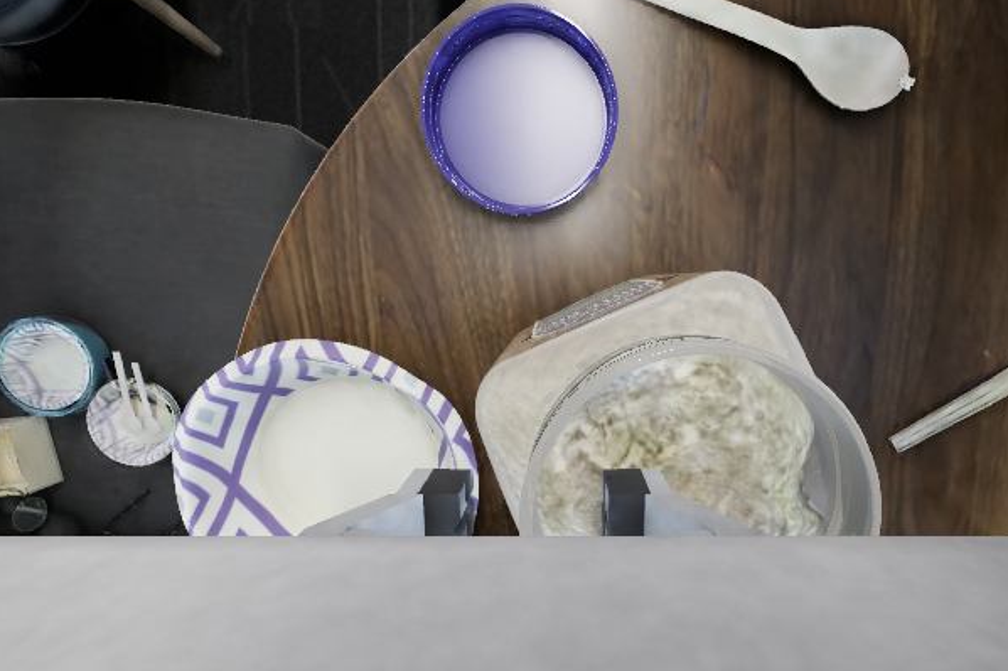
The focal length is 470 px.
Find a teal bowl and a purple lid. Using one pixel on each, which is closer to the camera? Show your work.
Teal bowl: at (96, 365), depth ≈ 86.7 cm
Purple lid: at (541, 69), depth ≈ 23.7 cm
Compare the depths: 23.7 < 86.7
Closer to the camera: purple lid
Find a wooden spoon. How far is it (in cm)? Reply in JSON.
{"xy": [843, 81], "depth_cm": 24.0}
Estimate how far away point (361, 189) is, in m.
0.25
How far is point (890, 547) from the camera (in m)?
0.07
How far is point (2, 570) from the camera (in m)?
0.06
